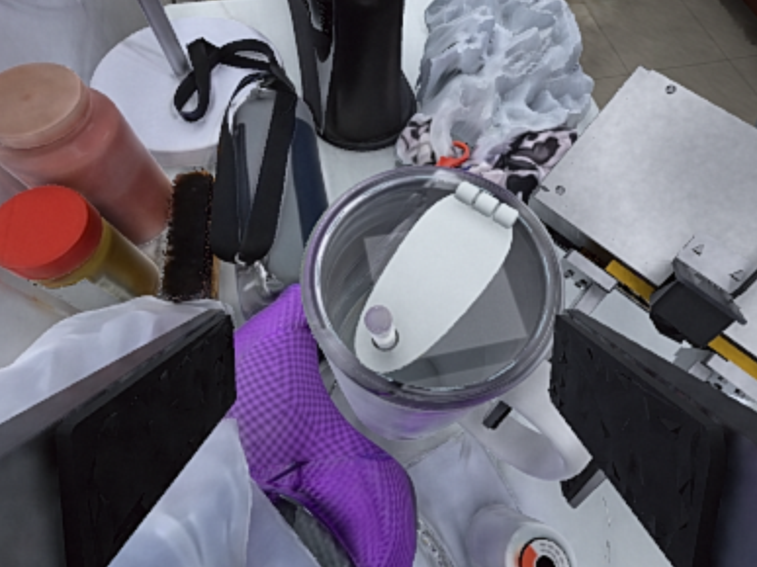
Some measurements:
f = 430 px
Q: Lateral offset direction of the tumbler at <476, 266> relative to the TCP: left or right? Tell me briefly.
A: Measured against the claw, the tumbler at <476, 266> lies right.
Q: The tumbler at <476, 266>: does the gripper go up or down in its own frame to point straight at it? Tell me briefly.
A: Move the gripper up.
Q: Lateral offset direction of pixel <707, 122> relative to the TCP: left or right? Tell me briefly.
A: Measured against the claw, pixel <707, 122> lies right.
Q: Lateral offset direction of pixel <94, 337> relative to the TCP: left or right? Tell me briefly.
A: Measured against the claw, pixel <94, 337> lies left.
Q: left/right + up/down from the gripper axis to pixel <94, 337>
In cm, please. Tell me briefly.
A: It's 20 cm to the left and 5 cm down.
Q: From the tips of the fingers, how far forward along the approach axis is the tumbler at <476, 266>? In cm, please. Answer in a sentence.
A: The tumbler at <476, 266> lies ahead of the gripper tips, along the gripper axis, by 7 cm.
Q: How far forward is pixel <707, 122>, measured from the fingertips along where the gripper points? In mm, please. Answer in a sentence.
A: For the fingertips to be even with pixel <707, 122>, the arm must advance 108 mm.
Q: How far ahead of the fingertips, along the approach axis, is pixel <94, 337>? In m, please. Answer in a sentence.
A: To be level with pixel <94, 337>, the gripper must still advance 0.17 m.
